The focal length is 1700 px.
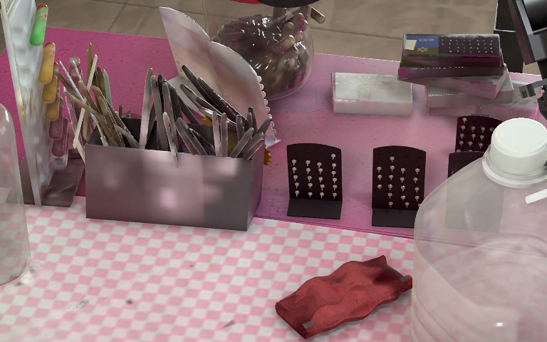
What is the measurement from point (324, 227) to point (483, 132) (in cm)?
21.7

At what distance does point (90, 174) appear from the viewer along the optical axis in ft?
6.128

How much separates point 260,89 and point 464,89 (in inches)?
9.91

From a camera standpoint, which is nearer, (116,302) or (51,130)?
(116,302)

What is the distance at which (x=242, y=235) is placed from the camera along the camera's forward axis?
1880 mm

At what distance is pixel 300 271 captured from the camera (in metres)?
1.830

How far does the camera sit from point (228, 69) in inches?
78.22

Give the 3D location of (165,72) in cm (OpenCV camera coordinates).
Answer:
(-13.5, -12.4, 213.9)

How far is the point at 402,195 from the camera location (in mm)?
1893

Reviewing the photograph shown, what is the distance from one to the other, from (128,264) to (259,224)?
0.516ft

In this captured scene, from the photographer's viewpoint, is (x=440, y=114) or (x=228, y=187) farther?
(x=440, y=114)

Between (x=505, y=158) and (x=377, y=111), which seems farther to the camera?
(x=377, y=111)

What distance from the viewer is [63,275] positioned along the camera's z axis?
71.95 inches

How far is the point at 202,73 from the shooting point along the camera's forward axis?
2.068 metres

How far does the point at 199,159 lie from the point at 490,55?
39.4 centimetres

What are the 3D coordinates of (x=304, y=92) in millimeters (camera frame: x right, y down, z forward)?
(38, -96, 2101)

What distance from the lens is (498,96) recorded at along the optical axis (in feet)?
6.682
